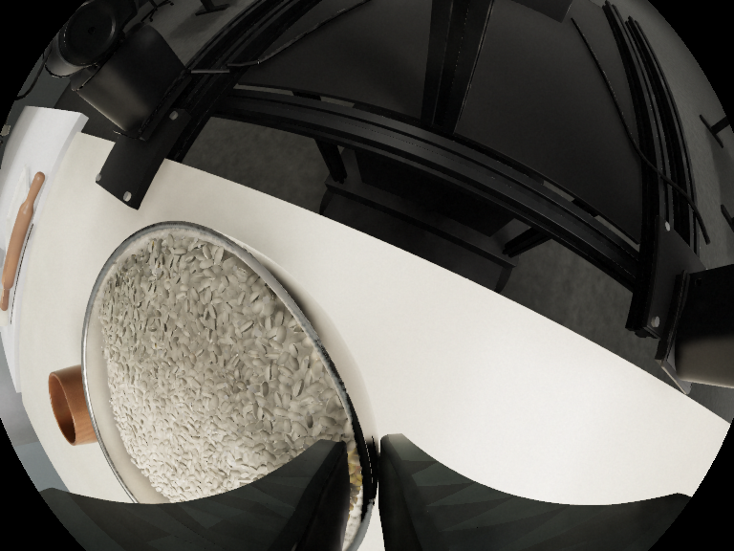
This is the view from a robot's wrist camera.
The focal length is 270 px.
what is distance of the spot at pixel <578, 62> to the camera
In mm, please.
205 millimeters
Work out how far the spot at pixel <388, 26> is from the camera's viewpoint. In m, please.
0.231 meters
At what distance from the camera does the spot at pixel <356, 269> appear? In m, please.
0.170 meters
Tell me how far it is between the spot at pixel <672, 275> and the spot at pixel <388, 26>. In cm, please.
40.9 centimeters
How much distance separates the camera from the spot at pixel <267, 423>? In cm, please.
6.2 centimeters
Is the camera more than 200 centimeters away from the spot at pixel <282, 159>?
nope
